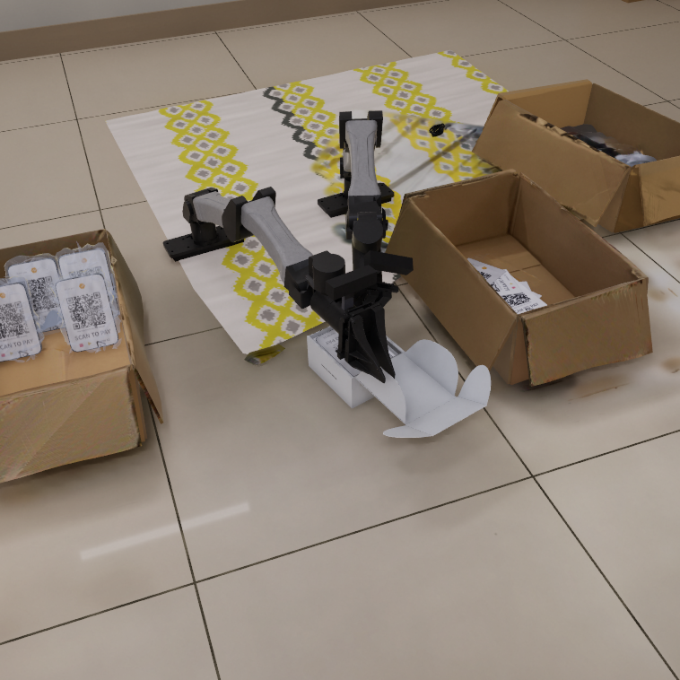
Who's closer to the camera, the brown carton at pixel (53, 416) or the spot at (545, 173)? Answer: The brown carton at pixel (53, 416) is the nearer one.
Distance between the brown carton at pixel (53, 416) and the white cardboard box at pixel (419, 394) please
Give it in feet. Round it. Answer: I get 2 ft.
Can you tell how far the spot at (368, 117) is from the camera in feet? Round it. Answer: The spot at (368, 117) sits about 5 ft away.
How far is the spot at (64, 394) located from the spot at (497, 143) in feet? Round it. Answer: Roughly 4 ft in a straight line.
How far into the scene is the white cardboard box at pixel (419, 394), counting from the camera in feet? Round it. Answer: 5 ft, roughly.
What distance is the spot at (497, 143) from the camera at in feet? Round it. Answer: Roughly 7 ft from the viewpoint.
What's the camera depth reading for the spot at (64, 394) in feet? Round it. Answer: The depth is 4 ft.
